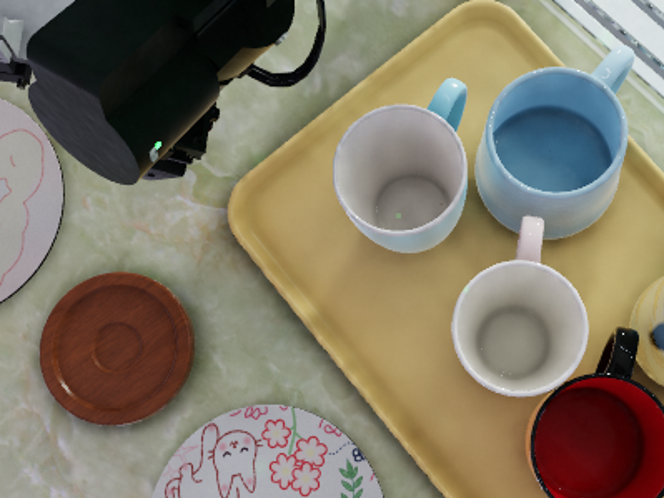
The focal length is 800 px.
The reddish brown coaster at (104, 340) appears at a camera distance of 573 millimeters.
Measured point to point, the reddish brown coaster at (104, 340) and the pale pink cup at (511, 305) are 294 millimeters apart.
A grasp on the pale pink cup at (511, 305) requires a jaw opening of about 77 millimeters.
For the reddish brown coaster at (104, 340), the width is 111 millimeters.
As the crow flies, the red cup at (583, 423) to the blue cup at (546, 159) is 192 millimeters.
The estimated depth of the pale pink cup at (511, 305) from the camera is 562 millimeters.
